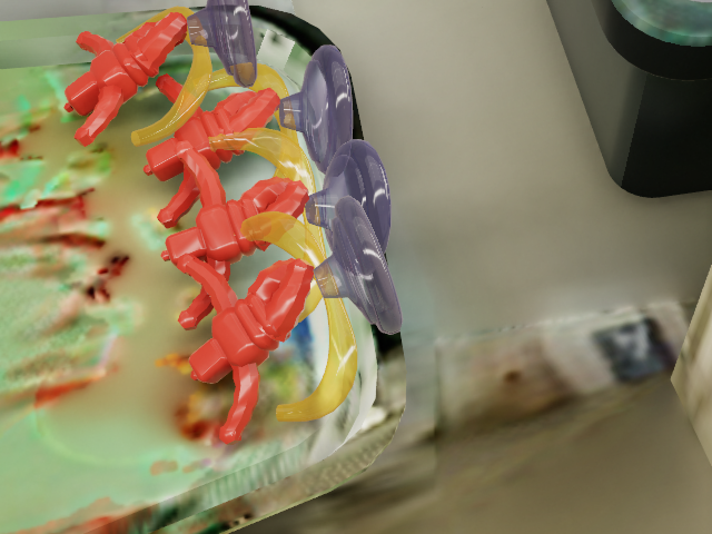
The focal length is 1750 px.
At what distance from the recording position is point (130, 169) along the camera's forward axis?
1.690ft

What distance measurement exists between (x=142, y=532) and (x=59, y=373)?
0.052 metres

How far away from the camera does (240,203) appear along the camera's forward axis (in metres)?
0.475

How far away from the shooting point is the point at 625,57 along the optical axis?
0.473 meters

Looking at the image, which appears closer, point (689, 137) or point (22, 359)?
point (22, 359)

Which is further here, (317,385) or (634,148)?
(634,148)

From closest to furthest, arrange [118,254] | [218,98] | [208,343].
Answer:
1. [208,343]
2. [118,254]
3. [218,98]

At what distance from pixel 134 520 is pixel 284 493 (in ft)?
0.130

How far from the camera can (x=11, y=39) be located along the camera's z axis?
1.767 feet

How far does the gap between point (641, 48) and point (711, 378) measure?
9.2 cm

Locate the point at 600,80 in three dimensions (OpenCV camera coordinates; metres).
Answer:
(0.075, -0.057, 0.537)

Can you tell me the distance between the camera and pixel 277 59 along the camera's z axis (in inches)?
21.56

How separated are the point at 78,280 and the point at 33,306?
0.015m

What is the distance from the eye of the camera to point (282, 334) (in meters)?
0.452

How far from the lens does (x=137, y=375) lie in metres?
0.475

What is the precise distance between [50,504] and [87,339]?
5.1 cm

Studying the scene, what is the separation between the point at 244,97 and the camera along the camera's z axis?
1.643 feet

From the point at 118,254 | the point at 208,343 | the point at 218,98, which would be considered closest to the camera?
the point at 208,343

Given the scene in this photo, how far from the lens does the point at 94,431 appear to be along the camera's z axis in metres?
0.465

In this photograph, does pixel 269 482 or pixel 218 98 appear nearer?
pixel 269 482

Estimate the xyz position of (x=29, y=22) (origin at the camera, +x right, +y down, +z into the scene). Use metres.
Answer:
(-0.102, -0.076, 0.543)

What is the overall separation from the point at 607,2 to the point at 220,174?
125 mm

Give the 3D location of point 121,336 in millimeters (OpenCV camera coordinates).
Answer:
(-65, 19, 482)
